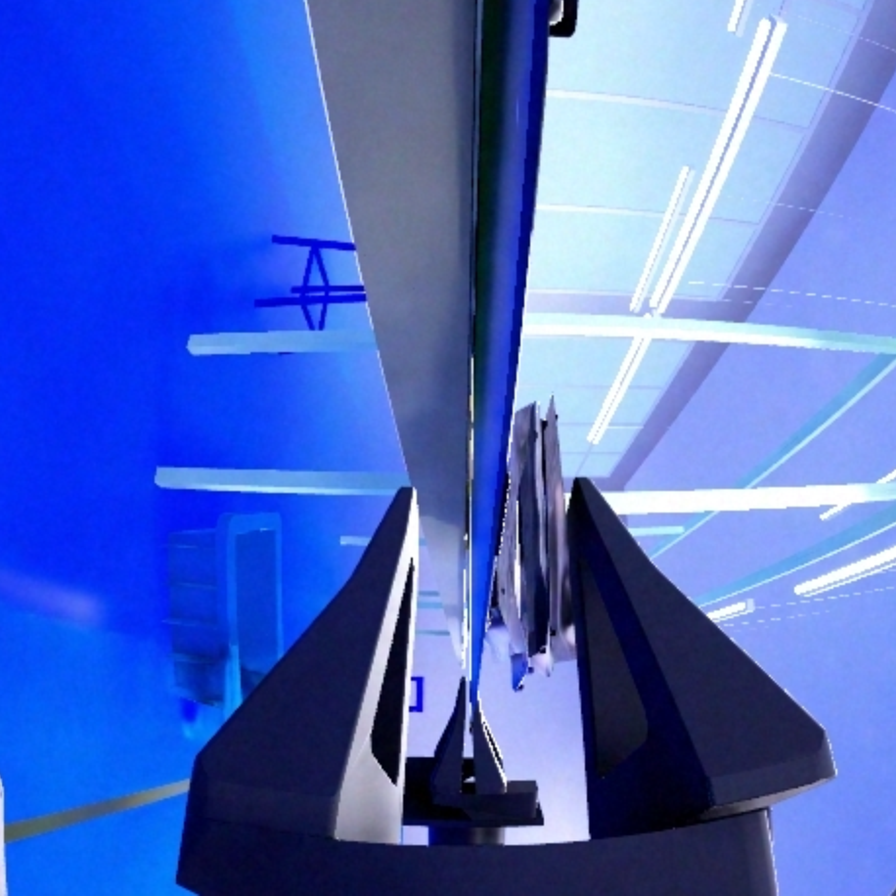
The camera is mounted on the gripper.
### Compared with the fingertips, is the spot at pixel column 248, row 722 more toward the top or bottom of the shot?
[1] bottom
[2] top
1

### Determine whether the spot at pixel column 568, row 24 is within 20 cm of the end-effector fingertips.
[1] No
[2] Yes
2

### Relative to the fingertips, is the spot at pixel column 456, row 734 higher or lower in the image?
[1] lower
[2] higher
1

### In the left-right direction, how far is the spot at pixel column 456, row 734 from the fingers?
1.2 cm to the left

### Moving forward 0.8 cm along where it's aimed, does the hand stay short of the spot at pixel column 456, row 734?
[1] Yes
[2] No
1

